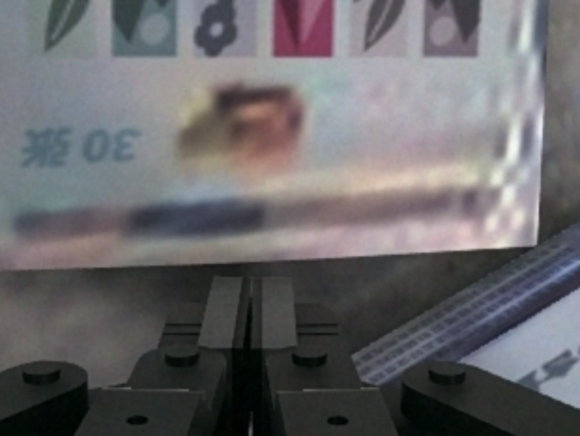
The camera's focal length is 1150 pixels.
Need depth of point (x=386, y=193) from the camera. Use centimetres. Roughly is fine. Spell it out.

twenty centimetres

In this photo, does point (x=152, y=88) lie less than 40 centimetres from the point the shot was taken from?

yes

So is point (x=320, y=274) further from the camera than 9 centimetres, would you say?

yes

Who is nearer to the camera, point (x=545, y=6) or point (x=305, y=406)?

point (x=305, y=406)

